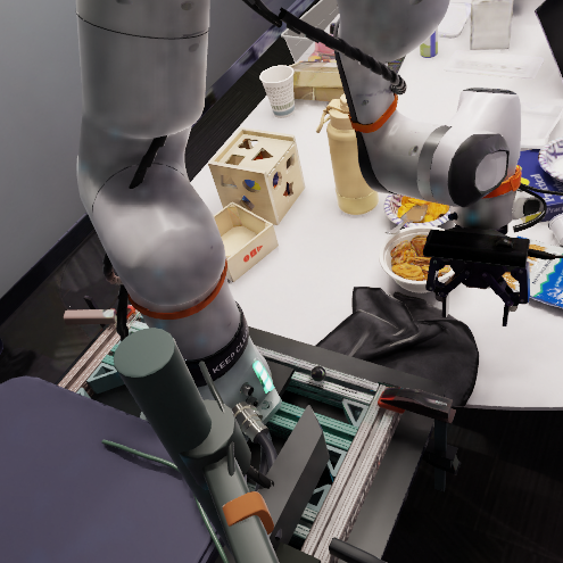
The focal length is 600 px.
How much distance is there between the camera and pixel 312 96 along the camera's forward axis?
1.66 m

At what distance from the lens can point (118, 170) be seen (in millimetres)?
617

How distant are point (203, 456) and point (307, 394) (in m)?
0.52

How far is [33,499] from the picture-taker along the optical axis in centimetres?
62.7

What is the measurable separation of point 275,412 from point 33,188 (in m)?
1.90

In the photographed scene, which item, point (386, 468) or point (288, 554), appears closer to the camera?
point (288, 554)

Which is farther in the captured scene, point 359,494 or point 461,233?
point 461,233

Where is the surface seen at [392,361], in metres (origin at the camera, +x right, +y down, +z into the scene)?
(0.192, 0.137, 1.021)

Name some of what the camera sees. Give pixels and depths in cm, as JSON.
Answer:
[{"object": "wooden shape sorter cube", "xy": [275, 207], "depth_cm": 130.4}]

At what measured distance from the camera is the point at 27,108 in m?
2.30

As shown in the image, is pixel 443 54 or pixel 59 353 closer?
pixel 443 54

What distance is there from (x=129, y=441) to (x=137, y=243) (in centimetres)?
23.2

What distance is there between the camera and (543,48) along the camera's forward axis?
1.64m

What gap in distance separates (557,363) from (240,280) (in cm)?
61.8

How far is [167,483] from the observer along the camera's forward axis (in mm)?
610

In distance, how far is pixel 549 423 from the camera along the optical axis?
1.66 meters

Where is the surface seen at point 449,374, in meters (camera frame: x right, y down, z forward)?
(0.279, 0.155, 0.978)

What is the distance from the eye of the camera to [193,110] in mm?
563
